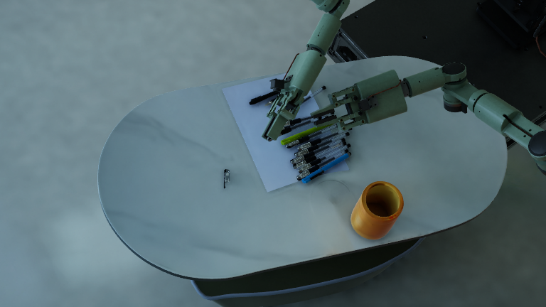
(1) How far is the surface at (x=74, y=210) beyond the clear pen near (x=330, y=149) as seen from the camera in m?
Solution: 0.35 m
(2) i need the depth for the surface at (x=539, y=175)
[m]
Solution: 2.93 m
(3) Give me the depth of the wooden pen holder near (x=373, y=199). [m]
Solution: 2.20 m
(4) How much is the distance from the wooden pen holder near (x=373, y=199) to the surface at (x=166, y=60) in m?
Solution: 0.99 m
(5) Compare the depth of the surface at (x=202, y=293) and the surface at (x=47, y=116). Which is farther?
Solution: the surface at (x=47, y=116)
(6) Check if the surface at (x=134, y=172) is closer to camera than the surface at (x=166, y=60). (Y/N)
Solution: Y
